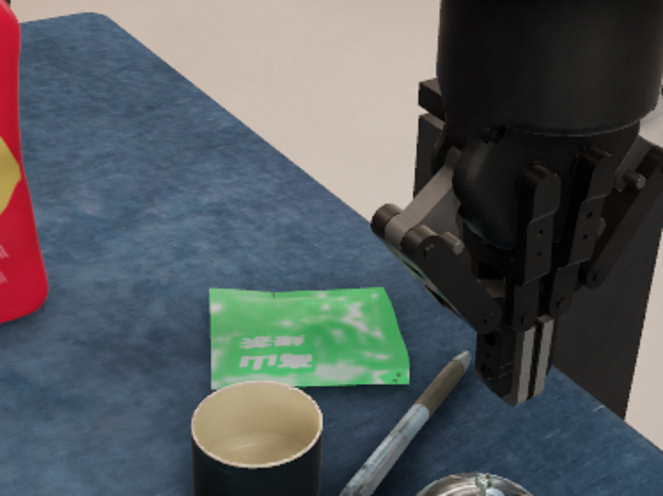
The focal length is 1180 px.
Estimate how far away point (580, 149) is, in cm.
40.3
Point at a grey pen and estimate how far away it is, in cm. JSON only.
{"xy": [433, 399], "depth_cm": 58.8}
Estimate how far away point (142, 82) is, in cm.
90.3
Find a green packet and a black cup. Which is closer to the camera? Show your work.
Green packet: pixel (240, 349), depth ≈ 61.8 cm
Black cup: pixel (257, 427), depth ≈ 55.3 cm
Depths: 55.3 < 61.8
Answer: black cup
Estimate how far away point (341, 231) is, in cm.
73.9
